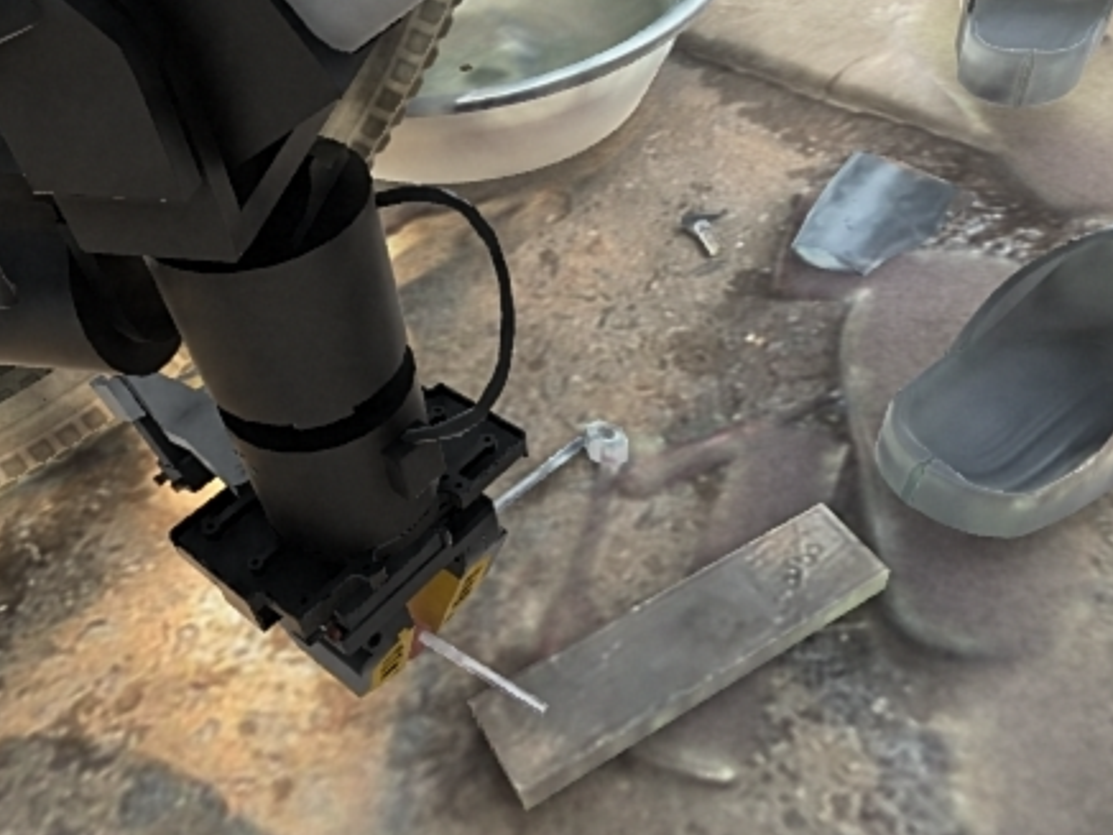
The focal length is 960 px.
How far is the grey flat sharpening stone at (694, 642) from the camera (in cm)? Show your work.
Actual size ≈ 19.2 cm
Opposite edges: (495, 755), (867, 546)
Apparent size = √((867 - 495)² + (755 - 546)²) = 427 px
Distance from the camera = focal length · actual size / apparent size = 960 · 19.2 / 427 = 43.2 cm
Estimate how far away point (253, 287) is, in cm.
21.2
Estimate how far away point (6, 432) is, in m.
0.51
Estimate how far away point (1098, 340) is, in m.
0.48
